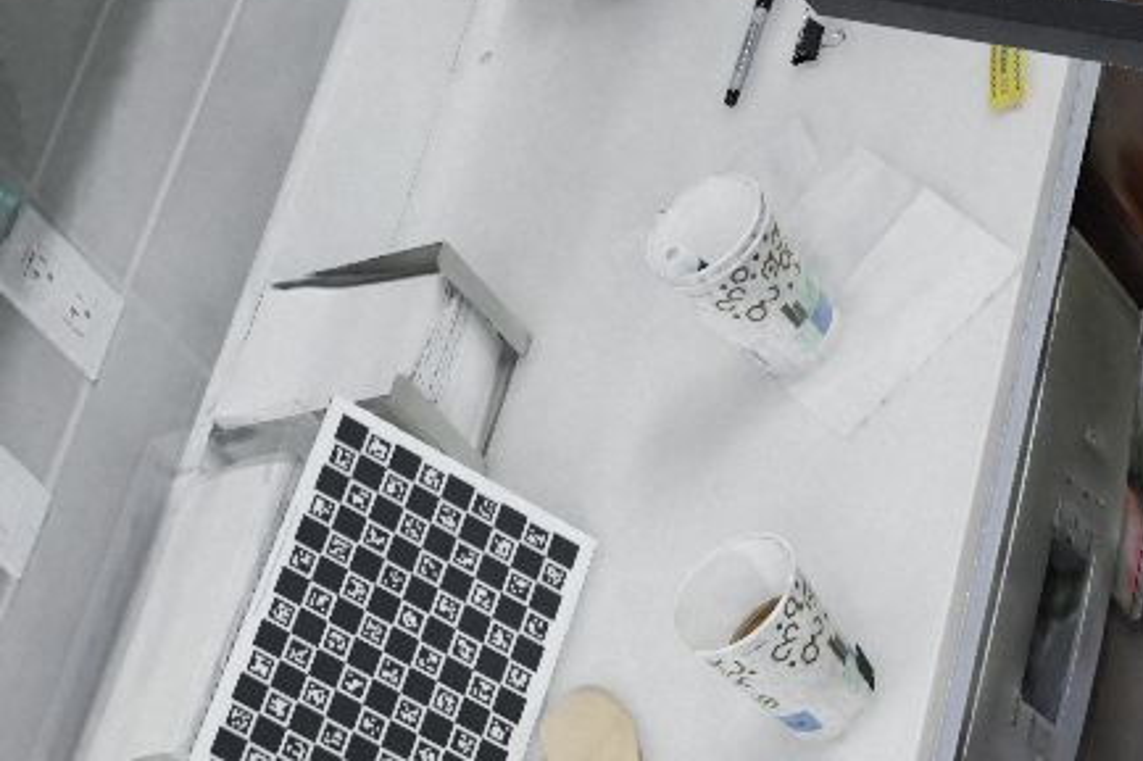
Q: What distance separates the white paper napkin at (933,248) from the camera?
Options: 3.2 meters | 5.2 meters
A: 3.2 meters
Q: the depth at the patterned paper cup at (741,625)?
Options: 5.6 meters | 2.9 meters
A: 2.9 meters
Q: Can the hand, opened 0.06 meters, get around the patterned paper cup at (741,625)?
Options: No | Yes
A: No
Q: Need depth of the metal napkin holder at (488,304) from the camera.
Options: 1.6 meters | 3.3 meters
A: 3.3 meters
